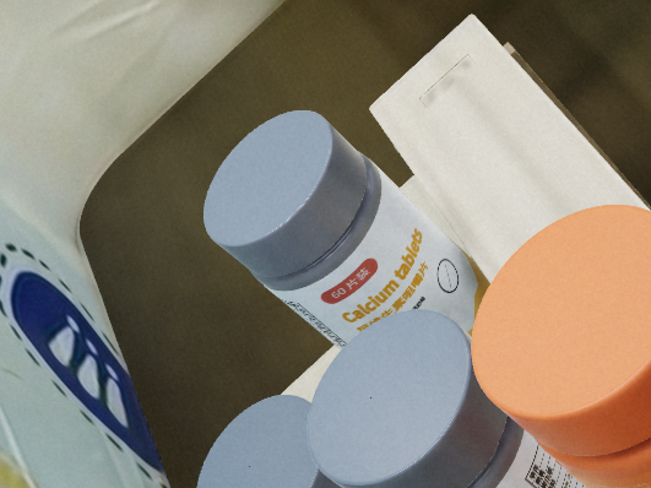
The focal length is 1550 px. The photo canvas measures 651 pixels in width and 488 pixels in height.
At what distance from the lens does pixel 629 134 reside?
67.9 centimetres

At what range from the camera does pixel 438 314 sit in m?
0.40

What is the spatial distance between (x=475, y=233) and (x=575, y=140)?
0.04m

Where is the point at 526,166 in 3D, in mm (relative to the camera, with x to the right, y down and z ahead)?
(67, -26, 520)

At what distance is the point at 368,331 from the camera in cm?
41.4

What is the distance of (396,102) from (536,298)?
268 millimetres

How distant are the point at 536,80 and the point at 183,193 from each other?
34.2cm

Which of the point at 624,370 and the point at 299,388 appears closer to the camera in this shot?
the point at 624,370

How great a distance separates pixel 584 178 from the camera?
19.62 inches

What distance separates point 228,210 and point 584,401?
20.5cm

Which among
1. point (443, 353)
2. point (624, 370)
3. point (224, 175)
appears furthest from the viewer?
point (224, 175)

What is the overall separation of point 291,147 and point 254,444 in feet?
0.30

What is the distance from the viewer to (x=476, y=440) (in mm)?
383

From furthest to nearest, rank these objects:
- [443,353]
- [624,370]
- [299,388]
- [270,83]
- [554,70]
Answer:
[270,83], [554,70], [299,388], [443,353], [624,370]

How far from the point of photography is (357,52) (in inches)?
33.46

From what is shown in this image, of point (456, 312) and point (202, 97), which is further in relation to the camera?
point (202, 97)

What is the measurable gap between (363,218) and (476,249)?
0.05m

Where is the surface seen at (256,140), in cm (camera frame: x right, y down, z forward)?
(-2.2, -3.3, 50.0)

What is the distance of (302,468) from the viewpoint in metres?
0.46

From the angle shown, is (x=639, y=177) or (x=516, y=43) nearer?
(x=639, y=177)

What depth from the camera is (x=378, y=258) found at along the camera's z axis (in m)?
0.48

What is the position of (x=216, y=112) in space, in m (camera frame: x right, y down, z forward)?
(-0.064, -0.077, 0.908)

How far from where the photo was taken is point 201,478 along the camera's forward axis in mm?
487
